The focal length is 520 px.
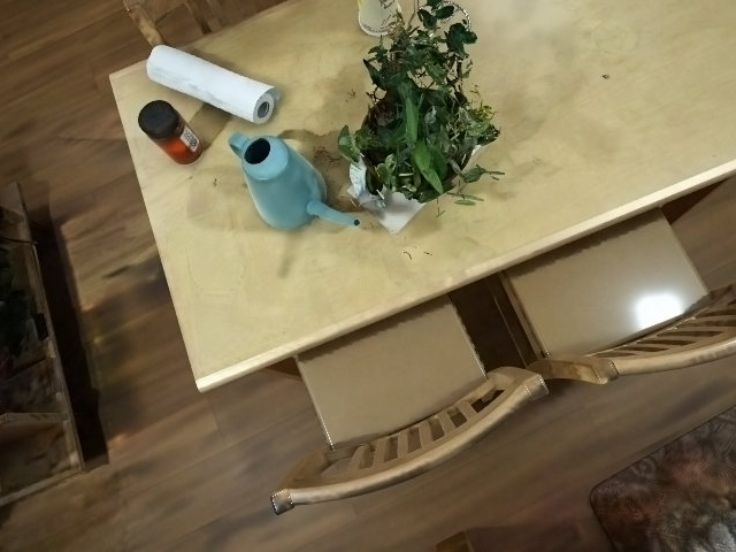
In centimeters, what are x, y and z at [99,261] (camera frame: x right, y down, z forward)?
(-96.4, -5.2, 190.4)

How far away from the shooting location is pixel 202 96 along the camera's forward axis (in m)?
1.08

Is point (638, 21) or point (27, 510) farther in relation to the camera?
point (27, 510)

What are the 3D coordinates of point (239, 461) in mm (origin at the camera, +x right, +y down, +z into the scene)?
(-404, 586, 1662)

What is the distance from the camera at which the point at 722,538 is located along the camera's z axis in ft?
4.66

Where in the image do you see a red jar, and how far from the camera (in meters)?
[185,137], 1.035 meters

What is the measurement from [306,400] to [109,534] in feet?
2.42

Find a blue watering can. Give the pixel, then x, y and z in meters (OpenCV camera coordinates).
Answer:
[281,185], at (-0.149, -0.155, 0.903)

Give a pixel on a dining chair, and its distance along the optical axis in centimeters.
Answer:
[613,266], 122.8 centimeters

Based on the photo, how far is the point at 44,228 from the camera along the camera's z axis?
1.94 meters

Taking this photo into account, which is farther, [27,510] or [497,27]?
[27,510]

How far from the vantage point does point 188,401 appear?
1.73m

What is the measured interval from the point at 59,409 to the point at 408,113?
4.848ft

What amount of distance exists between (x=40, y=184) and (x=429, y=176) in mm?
1783

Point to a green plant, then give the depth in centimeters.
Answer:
[400,154], 86.3 centimeters

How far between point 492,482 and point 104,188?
1706mm

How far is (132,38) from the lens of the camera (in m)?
2.14

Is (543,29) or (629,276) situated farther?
(629,276)

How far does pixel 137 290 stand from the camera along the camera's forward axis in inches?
73.07

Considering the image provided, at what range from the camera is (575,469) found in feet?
5.02

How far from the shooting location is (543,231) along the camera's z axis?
0.97 metres
